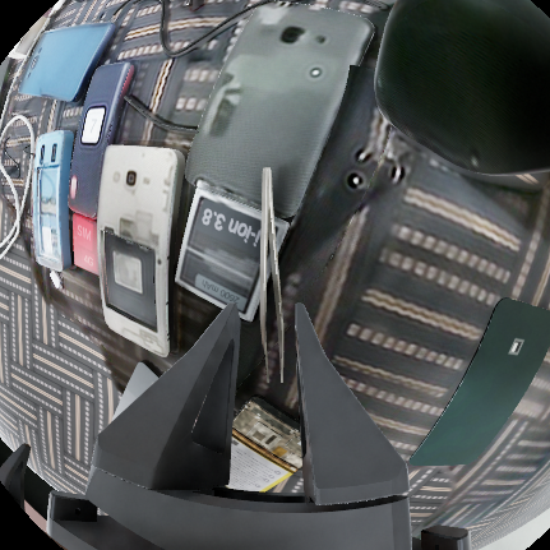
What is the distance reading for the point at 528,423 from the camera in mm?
103

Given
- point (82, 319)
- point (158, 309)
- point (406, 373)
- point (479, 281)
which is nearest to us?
point (479, 281)

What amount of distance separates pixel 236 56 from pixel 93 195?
0.436 ft

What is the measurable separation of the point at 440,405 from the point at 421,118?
162mm

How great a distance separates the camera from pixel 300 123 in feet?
0.332

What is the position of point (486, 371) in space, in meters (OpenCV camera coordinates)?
(0.130, 0.062, 0.106)

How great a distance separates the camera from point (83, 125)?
0.124 meters

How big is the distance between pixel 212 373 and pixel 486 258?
0.453 ft

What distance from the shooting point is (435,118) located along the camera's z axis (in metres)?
0.057

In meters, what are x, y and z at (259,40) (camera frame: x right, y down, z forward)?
(-0.011, -0.124, 0.090)

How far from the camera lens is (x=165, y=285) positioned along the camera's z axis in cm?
14.5

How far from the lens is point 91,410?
0.214m

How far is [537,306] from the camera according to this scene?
8.9 centimetres

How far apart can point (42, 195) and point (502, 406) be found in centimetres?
41.0

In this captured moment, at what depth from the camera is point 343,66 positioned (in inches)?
3.38

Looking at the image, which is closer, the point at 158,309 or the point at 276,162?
the point at 276,162

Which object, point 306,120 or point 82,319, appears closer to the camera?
point 306,120
